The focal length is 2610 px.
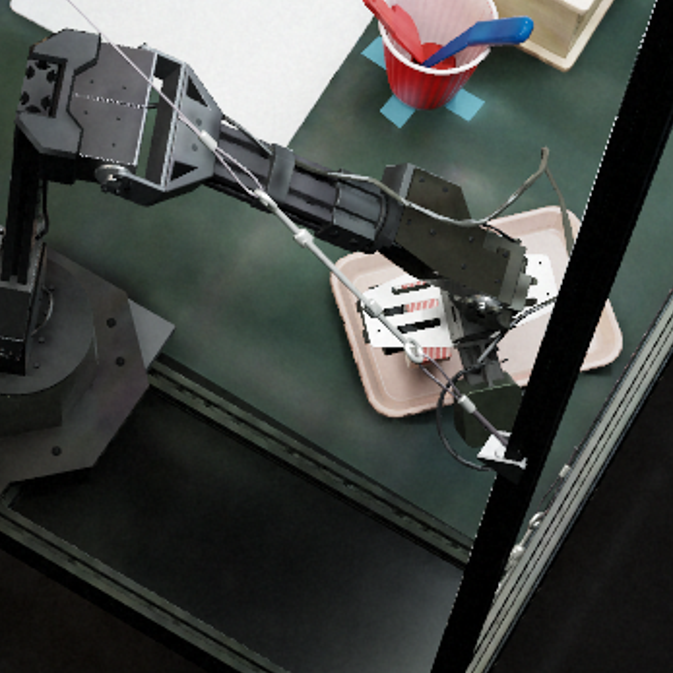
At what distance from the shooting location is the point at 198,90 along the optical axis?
5.753 ft

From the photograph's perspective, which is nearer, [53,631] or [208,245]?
[208,245]

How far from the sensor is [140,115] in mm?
1715

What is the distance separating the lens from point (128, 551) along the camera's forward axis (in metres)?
2.085

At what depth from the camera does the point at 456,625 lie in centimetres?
166.7

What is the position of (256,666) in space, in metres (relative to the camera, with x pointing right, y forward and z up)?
(-0.062, 2.040, -0.257)

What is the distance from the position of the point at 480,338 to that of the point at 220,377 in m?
0.280

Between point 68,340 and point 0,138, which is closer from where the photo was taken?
point 68,340

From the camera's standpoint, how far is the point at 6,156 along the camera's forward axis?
2.215 metres

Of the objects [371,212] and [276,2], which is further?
[276,2]

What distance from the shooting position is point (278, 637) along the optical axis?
6.776ft

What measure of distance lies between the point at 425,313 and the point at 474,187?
0.290 m

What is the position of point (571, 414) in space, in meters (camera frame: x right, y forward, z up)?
(0.194, 2.156, -0.064)

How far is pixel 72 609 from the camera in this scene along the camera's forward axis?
9.349 feet

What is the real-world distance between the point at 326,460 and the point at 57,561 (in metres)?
0.230

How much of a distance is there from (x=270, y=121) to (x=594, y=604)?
88.1 cm

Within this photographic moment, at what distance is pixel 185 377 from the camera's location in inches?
84.53
